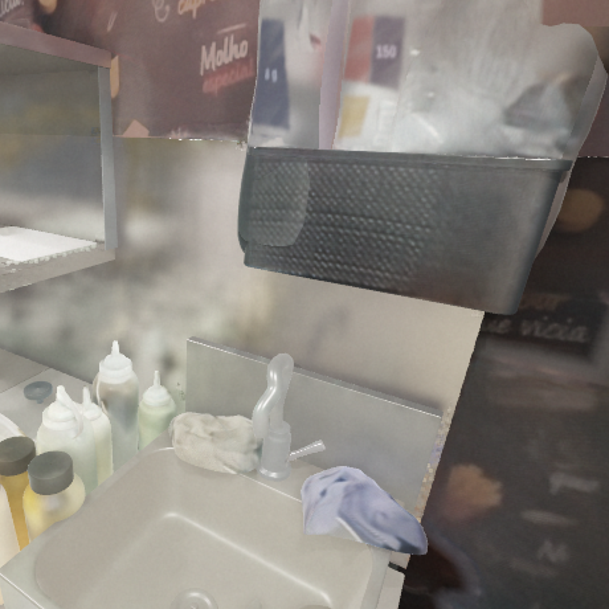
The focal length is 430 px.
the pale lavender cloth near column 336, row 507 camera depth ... 47.1 cm
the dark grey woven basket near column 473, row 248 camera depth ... 36.0 cm
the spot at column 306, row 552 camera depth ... 51.2 cm
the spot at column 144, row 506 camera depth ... 52.5 cm
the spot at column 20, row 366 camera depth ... 70.7 cm
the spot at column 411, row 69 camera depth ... 35.2 cm
